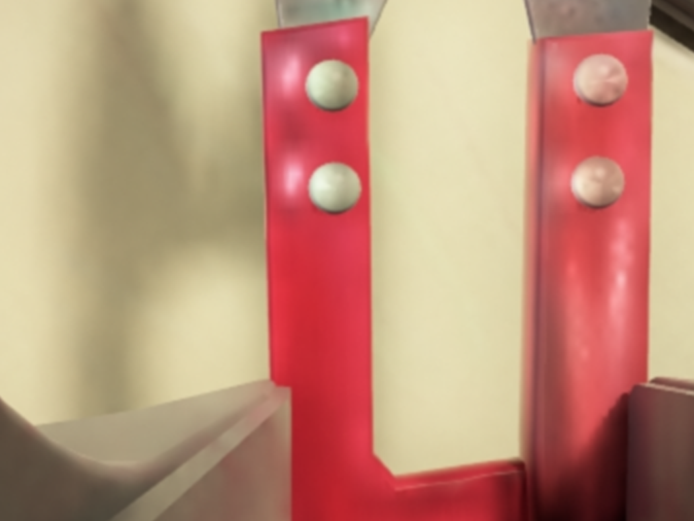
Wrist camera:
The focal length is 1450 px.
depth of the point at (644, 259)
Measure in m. 0.101 m
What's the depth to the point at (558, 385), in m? 0.102 m
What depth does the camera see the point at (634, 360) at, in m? 0.102 m
